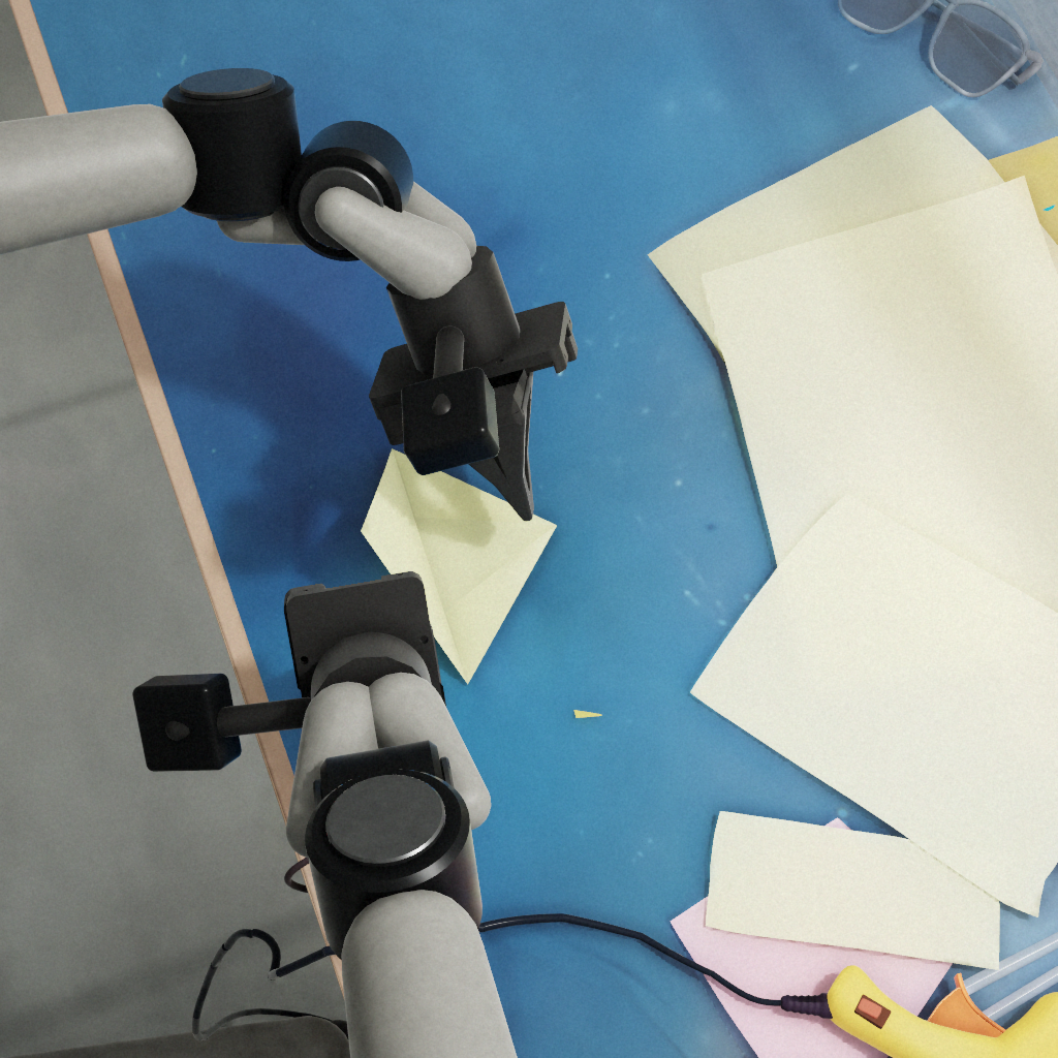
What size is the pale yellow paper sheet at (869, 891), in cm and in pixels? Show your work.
True span ≈ 15.1 cm
Endpoints: (709, 869), (1000, 910)
Span in the image = √((1000 - 709)² + (910 - 869)²) = 294 px
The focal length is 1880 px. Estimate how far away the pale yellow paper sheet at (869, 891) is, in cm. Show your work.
Distance from the camera = focal length · true span / span in the image = 1880 · 15.1 / 294 = 96.6 cm
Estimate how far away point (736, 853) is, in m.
0.98
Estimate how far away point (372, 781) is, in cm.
73.5
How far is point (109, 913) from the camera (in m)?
1.71
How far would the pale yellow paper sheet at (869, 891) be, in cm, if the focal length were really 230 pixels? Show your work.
Distance from the camera = focal length · true span / span in the image = 230 · 15.1 / 294 = 11.8 cm
